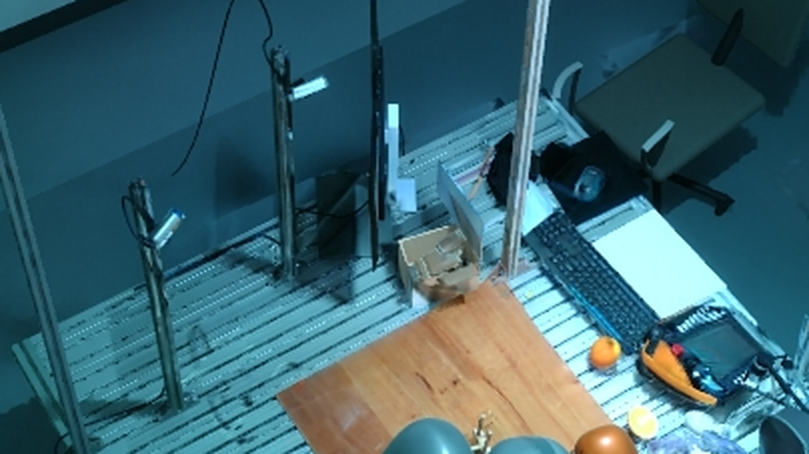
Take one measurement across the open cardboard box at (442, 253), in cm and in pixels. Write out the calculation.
Actual span ≈ 13.3 cm
Endpoints: (412, 264), (466, 246)
Span in pixels = √((466 − 412)² + (264 − 246)²) = 57 px
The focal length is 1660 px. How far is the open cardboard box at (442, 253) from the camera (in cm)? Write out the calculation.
Depth = focal length × actual span ÷ span in pixels = 1660 × 13.3 ÷ 57 = 387.3 cm
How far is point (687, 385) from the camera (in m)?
3.640
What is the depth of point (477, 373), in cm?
376.6
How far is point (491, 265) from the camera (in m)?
3.979
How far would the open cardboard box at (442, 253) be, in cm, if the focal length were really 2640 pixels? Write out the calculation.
Depth = focal length × actual span ÷ span in pixels = 2640 × 13.3 ÷ 57 = 616.0 cm
